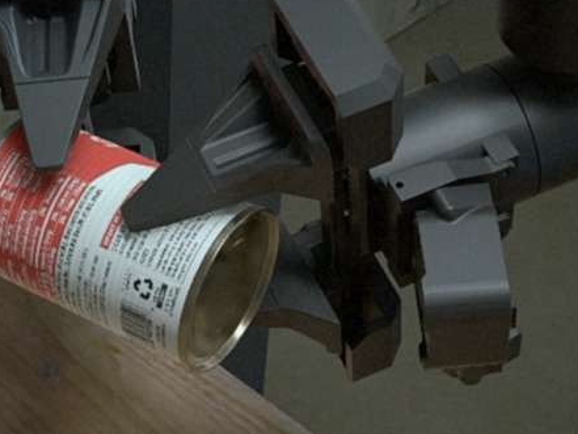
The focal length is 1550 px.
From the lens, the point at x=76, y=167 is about 0.576 m away.
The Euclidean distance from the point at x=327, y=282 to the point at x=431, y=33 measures 1.924 m.
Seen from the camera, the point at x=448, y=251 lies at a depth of 0.558 m.
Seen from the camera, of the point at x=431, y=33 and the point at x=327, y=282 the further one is the point at x=431, y=33.
